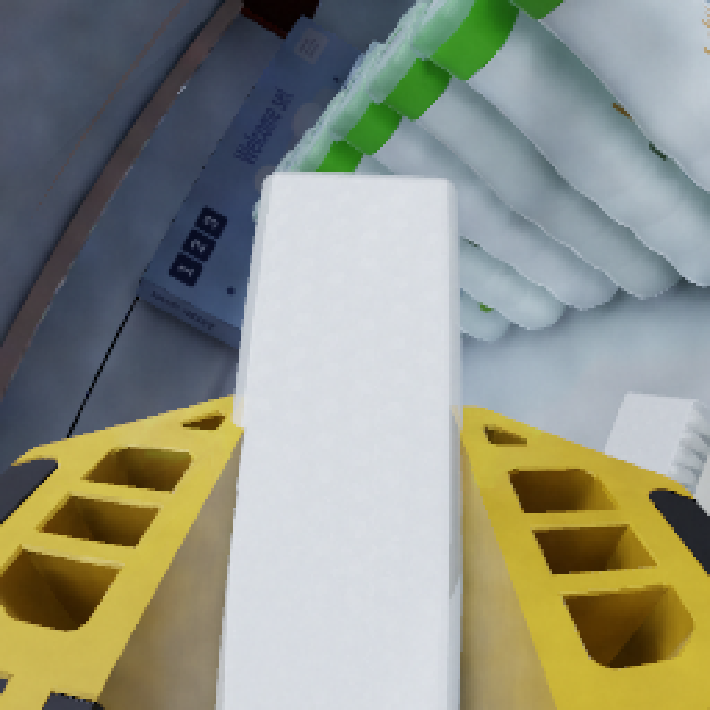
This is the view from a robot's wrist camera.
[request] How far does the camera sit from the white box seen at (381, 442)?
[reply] Somewhere near 0.082 metres.
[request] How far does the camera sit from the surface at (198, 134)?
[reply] Somewhere near 0.614 metres.
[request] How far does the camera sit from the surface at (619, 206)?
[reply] Somewhere near 0.234 metres.
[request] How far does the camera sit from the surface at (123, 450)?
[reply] Somewhere near 0.076 metres.
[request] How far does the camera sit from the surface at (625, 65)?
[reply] Somewhere near 0.176 metres.
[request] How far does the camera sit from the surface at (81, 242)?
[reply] Somewhere near 0.537 metres.
